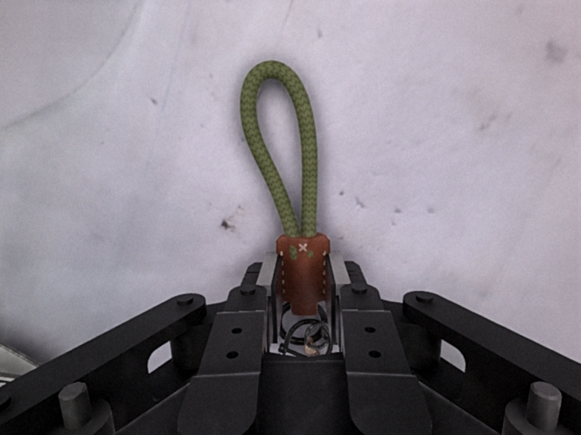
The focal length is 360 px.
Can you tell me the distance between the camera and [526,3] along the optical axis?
0.132 metres

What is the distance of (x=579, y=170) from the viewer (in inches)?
5.76

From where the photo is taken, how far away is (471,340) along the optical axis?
0.281 ft

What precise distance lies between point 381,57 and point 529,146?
6.9cm

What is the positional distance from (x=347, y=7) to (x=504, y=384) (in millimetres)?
130

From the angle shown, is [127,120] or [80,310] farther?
[80,310]

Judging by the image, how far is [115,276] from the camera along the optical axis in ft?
0.541

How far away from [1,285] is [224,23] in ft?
0.506

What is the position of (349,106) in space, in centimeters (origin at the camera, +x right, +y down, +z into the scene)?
(2.3, -4.4, 14.3)

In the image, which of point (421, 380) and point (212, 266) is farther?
point (212, 266)

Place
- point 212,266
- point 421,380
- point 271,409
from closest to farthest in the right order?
point 271,409
point 421,380
point 212,266

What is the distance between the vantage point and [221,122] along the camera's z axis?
0.147 meters

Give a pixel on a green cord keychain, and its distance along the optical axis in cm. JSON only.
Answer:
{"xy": [305, 252], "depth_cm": 14.4}

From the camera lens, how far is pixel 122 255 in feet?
0.532

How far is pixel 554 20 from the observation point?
13.4 cm

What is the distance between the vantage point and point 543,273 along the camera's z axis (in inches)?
6.21

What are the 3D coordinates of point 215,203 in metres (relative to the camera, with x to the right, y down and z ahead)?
(-0.032, -0.006, 0.155)

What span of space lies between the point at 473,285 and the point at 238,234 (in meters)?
0.106
